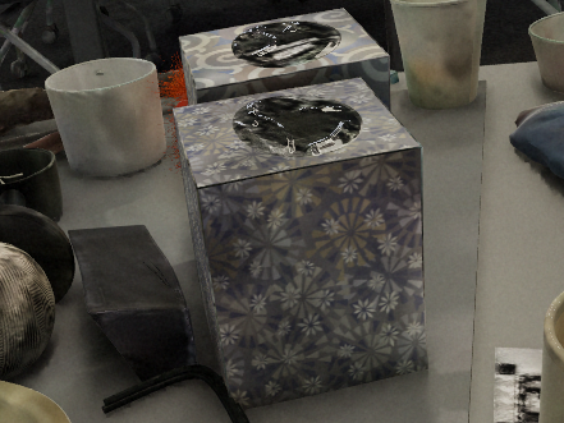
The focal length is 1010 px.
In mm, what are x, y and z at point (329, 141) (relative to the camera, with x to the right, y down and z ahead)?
(23, -34, 492)

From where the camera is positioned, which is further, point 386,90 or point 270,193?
point 386,90

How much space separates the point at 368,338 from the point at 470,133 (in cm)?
32.0

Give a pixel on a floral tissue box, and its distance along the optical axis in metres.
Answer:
[338, 226], 0.488 metres

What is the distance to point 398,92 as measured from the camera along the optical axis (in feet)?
2.920

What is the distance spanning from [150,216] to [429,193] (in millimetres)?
199

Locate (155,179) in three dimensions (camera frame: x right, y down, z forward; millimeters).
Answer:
(-99, -25, 786)

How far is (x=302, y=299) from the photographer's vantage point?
0.500 meters

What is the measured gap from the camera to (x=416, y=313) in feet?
1.709

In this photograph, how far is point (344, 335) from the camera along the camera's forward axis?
515mm

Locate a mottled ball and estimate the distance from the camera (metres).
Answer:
[7, 304], 0.542 metres

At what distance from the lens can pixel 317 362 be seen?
518 mm

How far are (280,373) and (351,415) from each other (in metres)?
0.041

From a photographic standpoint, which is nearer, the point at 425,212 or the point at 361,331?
the point at 361,331

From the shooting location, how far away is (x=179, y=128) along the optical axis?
53.4cm

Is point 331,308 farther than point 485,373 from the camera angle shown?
No

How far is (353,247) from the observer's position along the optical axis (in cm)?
49.5

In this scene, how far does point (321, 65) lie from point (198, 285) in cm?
16.0

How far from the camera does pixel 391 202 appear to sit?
490 millimetres
